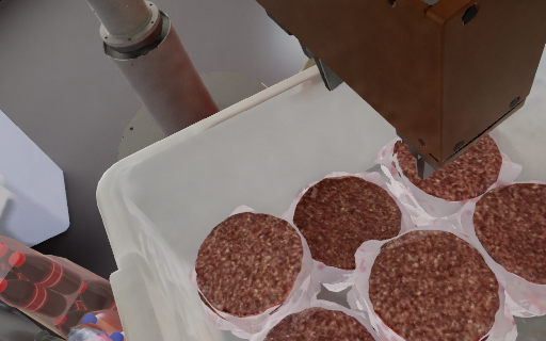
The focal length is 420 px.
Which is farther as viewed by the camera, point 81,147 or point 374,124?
point 81,147

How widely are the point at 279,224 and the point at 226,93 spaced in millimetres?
969

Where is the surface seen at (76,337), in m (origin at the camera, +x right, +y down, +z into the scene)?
(-0.459, 0.389, 0.990)

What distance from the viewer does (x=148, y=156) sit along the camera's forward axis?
40.1cm

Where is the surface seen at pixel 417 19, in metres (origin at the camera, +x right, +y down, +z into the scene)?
(0.037, -0.038, 0.108)

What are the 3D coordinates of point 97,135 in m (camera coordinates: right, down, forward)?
(-0.775, -0.153, 1.875)

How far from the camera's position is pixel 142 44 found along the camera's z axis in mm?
893

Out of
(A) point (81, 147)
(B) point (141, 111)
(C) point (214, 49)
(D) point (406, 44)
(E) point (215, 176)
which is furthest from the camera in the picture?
(C) point (214, 49)

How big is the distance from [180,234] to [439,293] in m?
0.281

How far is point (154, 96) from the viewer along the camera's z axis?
1000mm

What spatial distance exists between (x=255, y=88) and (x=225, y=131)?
0.962 m

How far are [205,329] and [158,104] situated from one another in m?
0.722

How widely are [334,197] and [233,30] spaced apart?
1710mm

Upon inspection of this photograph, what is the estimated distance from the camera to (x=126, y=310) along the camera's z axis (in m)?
0.314

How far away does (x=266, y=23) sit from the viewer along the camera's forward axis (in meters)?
2.016

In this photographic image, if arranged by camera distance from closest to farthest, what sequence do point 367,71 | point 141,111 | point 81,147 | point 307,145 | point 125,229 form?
point 367,71 → point 125,229 → point 307,145 → point 141,111 → point 81,147

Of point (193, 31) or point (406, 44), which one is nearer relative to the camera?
point (406, 44)

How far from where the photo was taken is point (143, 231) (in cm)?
40.2

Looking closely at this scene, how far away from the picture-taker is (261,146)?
1.493ft

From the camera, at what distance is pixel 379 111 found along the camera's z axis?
0.611ft

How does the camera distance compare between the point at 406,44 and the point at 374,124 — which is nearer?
the point at 406,44

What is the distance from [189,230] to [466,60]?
1.355 feet

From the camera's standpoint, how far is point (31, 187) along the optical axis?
1.488 meters
